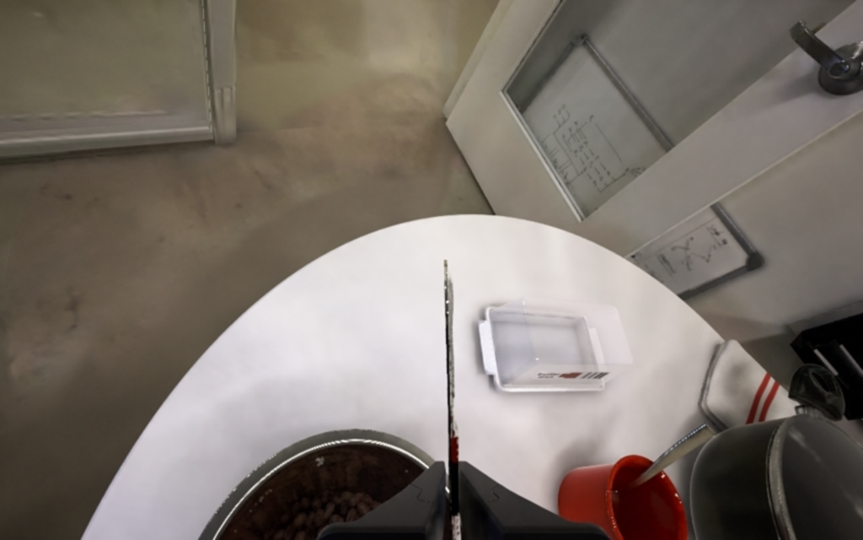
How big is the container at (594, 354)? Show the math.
Physical size ≈ 15.3 cm
Edge pixels: (493, 342), (627, 340)
Size in the image = sqrt((627 - 493)^2 + (342 - 340)^2) = 134 px
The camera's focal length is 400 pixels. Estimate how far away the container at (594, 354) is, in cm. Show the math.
Depth = focal length * physical size / size in the image = 400 * 15.3 / 134 = 45.7 cm
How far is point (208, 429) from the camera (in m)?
0.334
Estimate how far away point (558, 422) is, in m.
0.467
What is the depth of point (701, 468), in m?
0.478
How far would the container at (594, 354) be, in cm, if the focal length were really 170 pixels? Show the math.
Depth = focal length * physical size / size in the image = 170 * 15.3 / 134 = 19.4 cm
